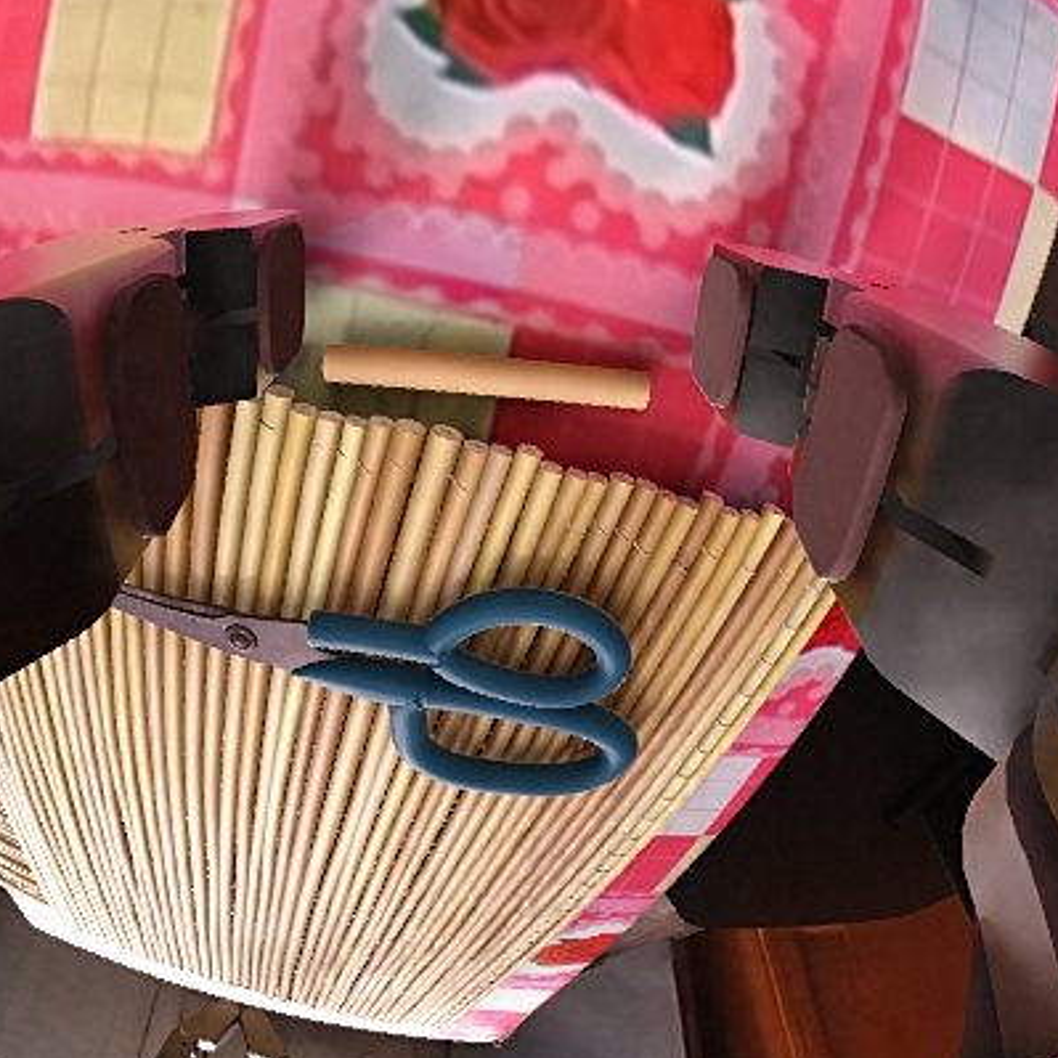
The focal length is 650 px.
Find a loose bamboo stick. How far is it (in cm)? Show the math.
Pixel: (489, 380)
Edges: (323, 361), (649, 390)
Span in the image = √((649 - 323)² + (390 - 361)²) = 327 px
Real span ≈ 8.2 cm
Depth = focal length × real span / span in the image = 650 × 8.2 / 327 = 16.3 cm
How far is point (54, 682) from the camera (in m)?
0.206
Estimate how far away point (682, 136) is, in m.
0.144
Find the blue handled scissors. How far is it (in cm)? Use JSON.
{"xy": [263, 640], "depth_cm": 17.9}
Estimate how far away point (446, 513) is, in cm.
17.0
